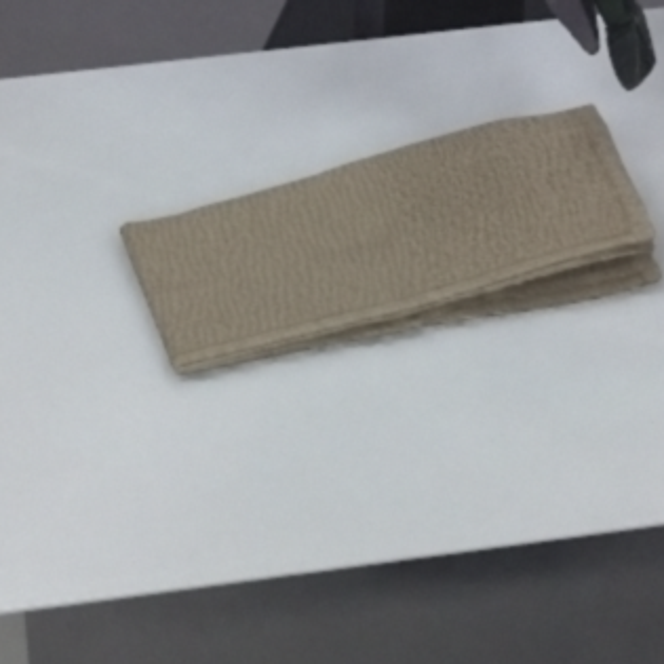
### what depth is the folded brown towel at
2.36m.

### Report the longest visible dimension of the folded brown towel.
0.40m.

